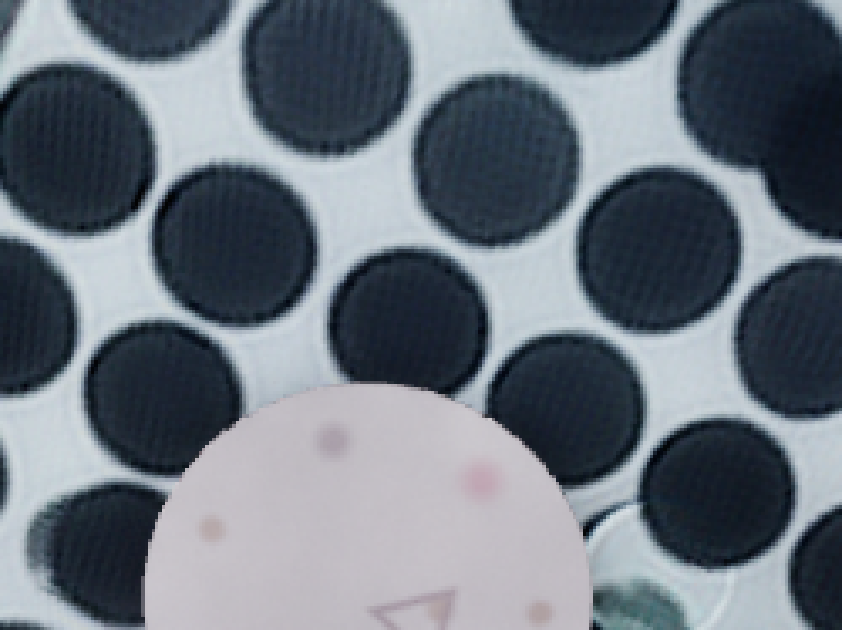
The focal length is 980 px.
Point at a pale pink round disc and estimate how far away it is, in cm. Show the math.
Location: (405, 604)
Edge pixels: (145, 596), (591, 596)
Size in the image = 591 − 145 = 446 px
Actual size ≈ 5.0 cm
Depth = focal length × actual size ÷ size in the image = 980 × 5.0 ÷ 446 = 11.0 cm
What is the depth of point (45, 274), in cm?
10.6
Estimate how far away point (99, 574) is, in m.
0.112
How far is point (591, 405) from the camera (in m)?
0.109
